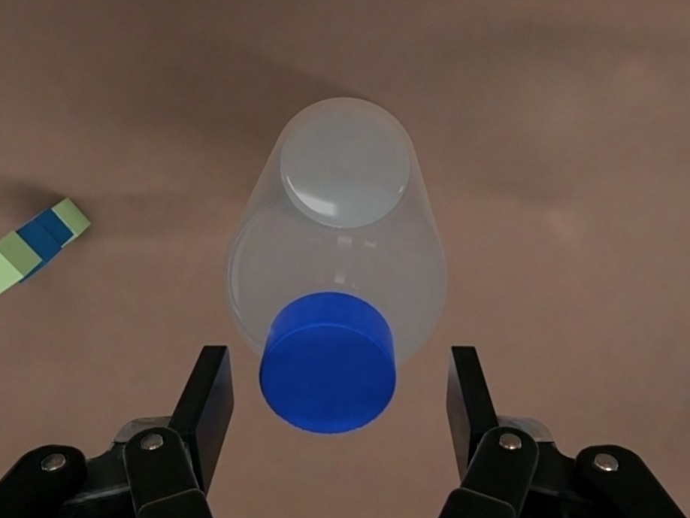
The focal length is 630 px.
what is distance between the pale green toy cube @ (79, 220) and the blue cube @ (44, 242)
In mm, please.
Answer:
40 mm
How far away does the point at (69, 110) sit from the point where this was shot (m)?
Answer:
0.351 m
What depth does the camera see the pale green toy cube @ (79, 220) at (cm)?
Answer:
37.0 cm
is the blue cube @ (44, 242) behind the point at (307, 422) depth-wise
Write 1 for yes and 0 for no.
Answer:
1
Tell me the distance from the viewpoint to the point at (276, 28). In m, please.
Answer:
0.330 m
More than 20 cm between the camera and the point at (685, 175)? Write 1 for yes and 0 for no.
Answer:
1
